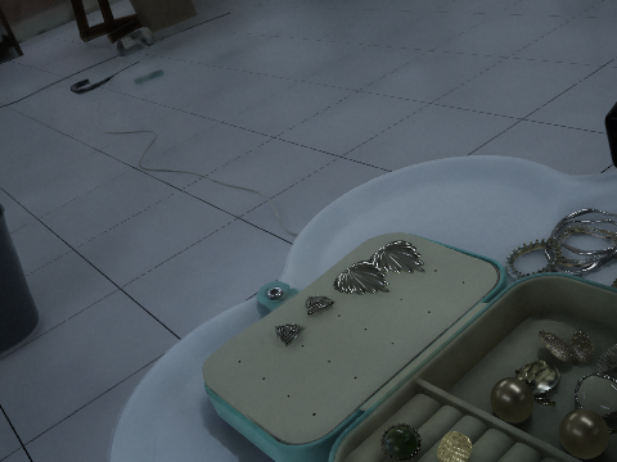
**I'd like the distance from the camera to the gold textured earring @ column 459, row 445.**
307 mm

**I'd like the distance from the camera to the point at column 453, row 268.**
423 mm

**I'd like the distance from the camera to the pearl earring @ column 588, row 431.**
301 mm

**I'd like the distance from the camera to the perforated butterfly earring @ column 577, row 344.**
358 mm

